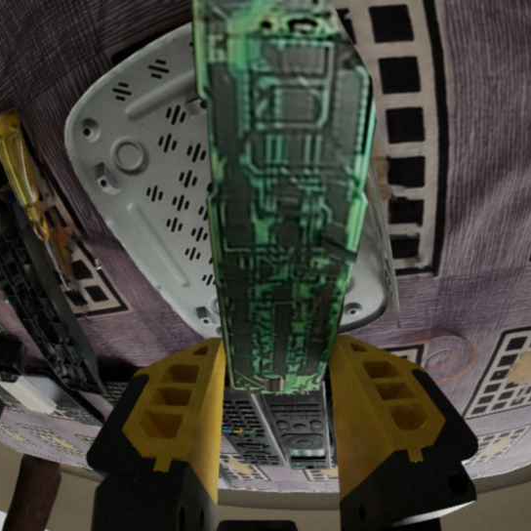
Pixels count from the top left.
Q1. Can you see if the yellow screwdriver @ (8, 140) is left of the fingertips?
A: No
B: Yes
A1. B

Q2. Test item: indicate whether the white charger @ (20, 384) is located left or right of the gripper.
A: left
B: right
A2. A

Q3. If the hand keeps moving straight where it points, how far until the fingertips are level with the yellow screwdriver @ (8, 140)?
A: 0.052m
B: 0.078m
A3. A

Q4. Quick check: fingertips to the black open remote casing @ (79, 369), along the approach axis, how far?
A: 0.025m
B: 0.117m
C: 0.054m
A4. C

